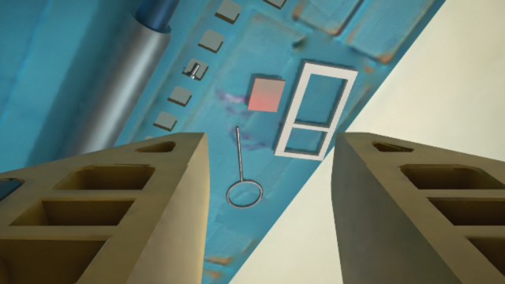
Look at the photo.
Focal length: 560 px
**Question:** aligned with the spot at pixel column 352, row 68 within 1 centimetre?
A. No
B. Yes
**Answer:** A

**Question:** does the gripper need to shift right to line up with the spot at pixel column 110, row 68
A. Yes
B. No
**Answer:** B

**Question:** you're the gripper. is the spot at pixel column 316, row 102 less than 3 centimetres from your fingertips?
A. Yes
B. No
**Answer:** B

**Question:** How far forward, along the gripper's axis, is the spot at pixel column 352, row 68 from the tips of the jaws?
A. 2.9 centimetres
B. 5.2 centimetres
C. 1.7 centimetres
D. 1.0 centimetres
**Answer:** B

